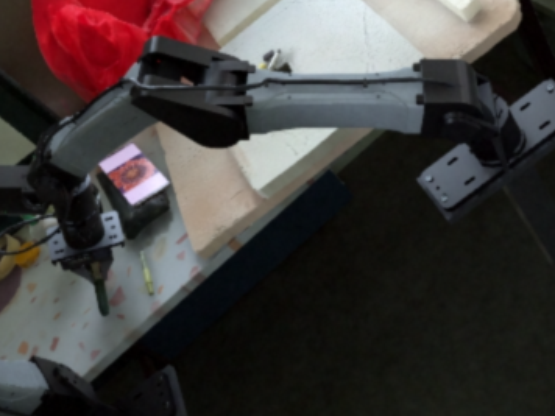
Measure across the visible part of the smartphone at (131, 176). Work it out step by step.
Real size ≈ 6.9 cm
Edge pixels: (117, 188), (149, 162)
Size in pixels = √((149 − 117)² + (188 − 162)²) = 41 px
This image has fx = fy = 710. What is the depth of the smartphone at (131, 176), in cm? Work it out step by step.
Depth = focal length × real size / size in pixels = 710 × 6.9 / 41 = 119.5 cm
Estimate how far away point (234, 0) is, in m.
1.29
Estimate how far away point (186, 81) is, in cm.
127.0
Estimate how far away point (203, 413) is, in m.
1.69
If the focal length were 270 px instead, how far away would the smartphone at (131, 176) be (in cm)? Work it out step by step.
Depth = focal length × real size / size in pixels = 270 × 6.9 / 41 = 45.4 cm
